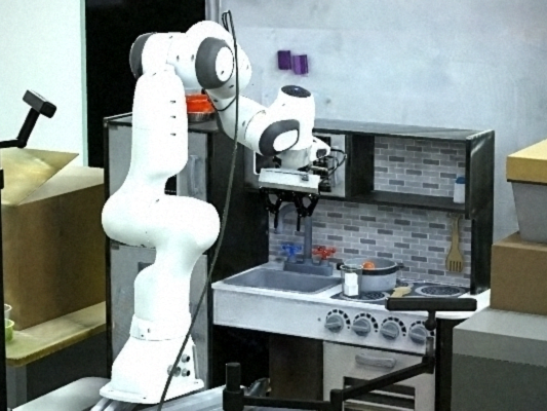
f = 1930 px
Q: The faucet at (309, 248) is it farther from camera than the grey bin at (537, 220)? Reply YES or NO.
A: YES.
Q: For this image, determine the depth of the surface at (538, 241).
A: Roughly 3.51 m.
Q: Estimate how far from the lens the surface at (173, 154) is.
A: Roughly 3.82 m.
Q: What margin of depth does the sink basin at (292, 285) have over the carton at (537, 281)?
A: Roughly 1.22 m.
